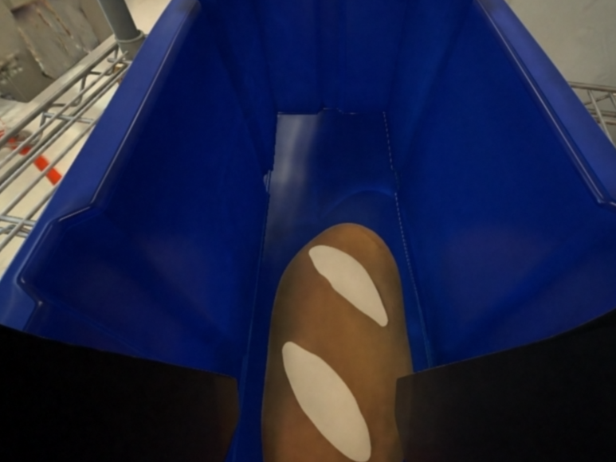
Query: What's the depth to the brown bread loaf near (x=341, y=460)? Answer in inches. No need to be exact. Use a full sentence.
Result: From the viewpoint of this photo, the brown bread loaf near (x=341, y=460) is 5 in away.
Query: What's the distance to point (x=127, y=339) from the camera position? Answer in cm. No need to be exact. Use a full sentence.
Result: Point (x=127, y=339) appears at a camera distance of 9 cm.
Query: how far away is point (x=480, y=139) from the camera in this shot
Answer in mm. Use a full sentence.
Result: The estimated depth of point (x=480, y=139) from the camera is 126 mm.
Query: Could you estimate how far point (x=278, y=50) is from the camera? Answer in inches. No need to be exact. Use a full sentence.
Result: The range from the camera to point (x=278, y=50) is 10 in.
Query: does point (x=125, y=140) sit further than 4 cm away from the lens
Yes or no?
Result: Yes
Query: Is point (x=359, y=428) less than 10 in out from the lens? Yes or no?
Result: Yes
